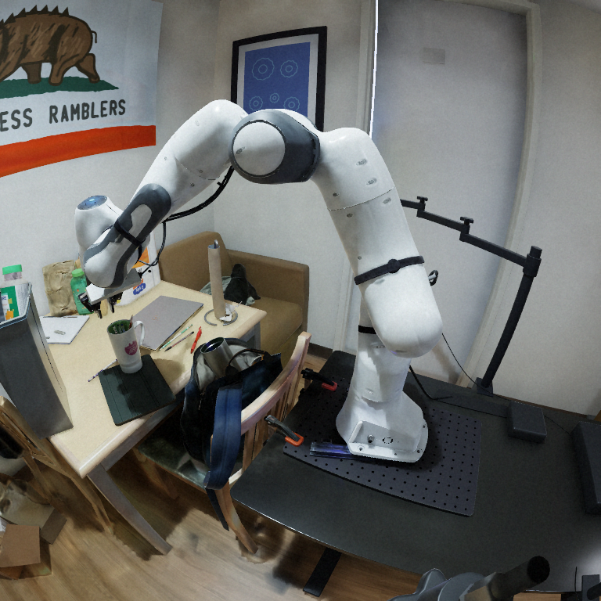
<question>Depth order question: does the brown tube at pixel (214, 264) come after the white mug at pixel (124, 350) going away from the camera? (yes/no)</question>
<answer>Yes.</answer>
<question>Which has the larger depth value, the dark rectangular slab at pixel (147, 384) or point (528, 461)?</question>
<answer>dark rectangular slab at pixel (147, 384)</answer>
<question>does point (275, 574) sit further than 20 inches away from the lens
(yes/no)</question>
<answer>Yes.</answer>
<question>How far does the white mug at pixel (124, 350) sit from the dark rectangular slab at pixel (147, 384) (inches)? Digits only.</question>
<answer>5</answer>
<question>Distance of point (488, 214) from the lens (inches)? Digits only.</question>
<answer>56</answer>
